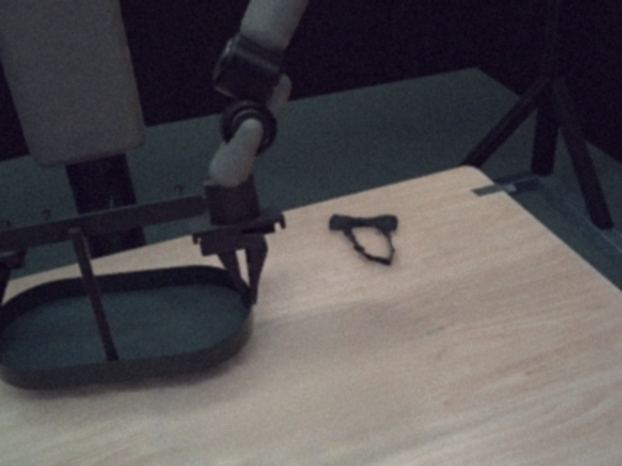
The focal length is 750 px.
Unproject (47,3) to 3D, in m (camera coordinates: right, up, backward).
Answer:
(-0.344, 0.300, -0.971)

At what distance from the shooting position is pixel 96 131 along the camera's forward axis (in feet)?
3.55

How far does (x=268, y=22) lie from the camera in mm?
770

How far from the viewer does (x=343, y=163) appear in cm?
249.4

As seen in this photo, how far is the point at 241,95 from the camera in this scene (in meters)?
0.78

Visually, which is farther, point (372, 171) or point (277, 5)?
point (372, 171)

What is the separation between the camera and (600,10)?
2.33 meters

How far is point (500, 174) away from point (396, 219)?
142.2cm

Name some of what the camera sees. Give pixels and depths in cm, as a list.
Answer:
- black oval holder (137, 322): 86.0 cm

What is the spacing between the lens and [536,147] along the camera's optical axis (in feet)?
7.29

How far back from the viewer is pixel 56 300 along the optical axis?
0.90 meters

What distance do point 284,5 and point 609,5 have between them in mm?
1836

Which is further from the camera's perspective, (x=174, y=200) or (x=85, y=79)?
(x=85, y=79)

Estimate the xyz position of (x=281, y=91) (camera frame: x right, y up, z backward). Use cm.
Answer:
(-3.1, 15.1, -79.4)

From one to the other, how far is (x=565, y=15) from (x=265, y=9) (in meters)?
1.46

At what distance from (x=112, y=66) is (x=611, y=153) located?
183.2cm

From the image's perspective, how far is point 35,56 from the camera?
100.0 cm

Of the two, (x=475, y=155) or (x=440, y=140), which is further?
(x=440, y=140)
